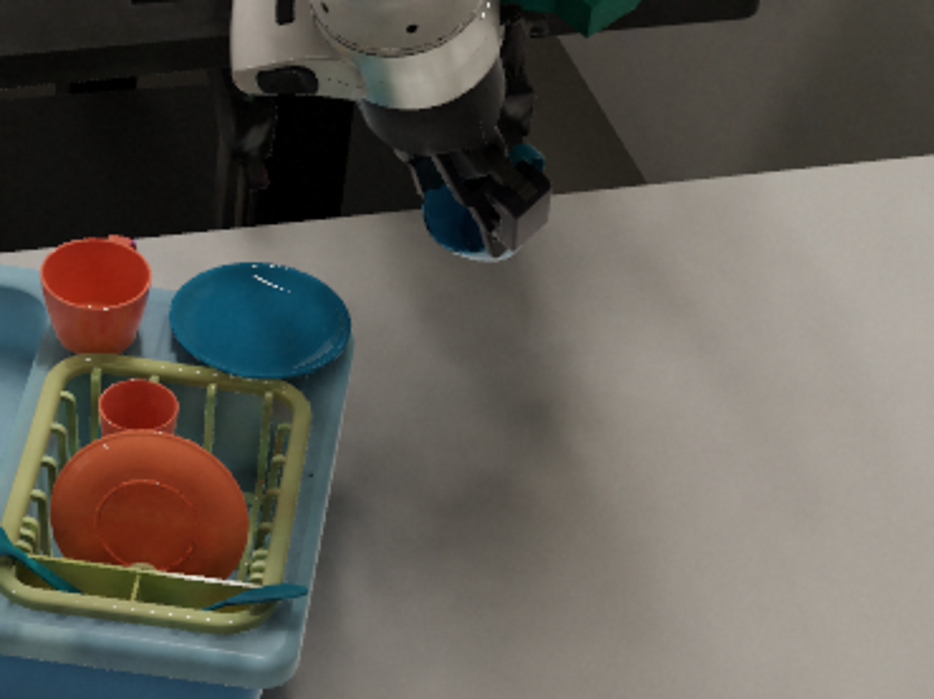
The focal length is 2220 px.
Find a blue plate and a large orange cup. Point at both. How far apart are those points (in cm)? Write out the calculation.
Blue plate: pixel (230, 319), depth ≈ 123.7 cm
Large orange cup: pixel (97, 314), depth ≈ 117.0 cm
Offset in the image plane ≈ 5.8 cm
Depth offset = 123.7 - 117.0 = 6.7 cm
Distance = sqrt(offset in the image plane^2 + depth offset^2) = sqrt(5.8^2 + 6.7^2) = 8.9 cm
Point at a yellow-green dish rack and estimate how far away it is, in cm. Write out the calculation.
Location: (145, 584)
Edges: (18, 471), (295, 517)
Apparent size = sqrt((295 - 18)^2 + (517 - 471)^2) = 281 px
Physical size ≈ 14.2 cm
Distance = focal length * physical size / apparent size = 2220 * 14.2 / 281 = 112.2 cm
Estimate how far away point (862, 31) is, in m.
2.16
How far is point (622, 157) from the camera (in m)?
2.71
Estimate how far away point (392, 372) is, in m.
1.39
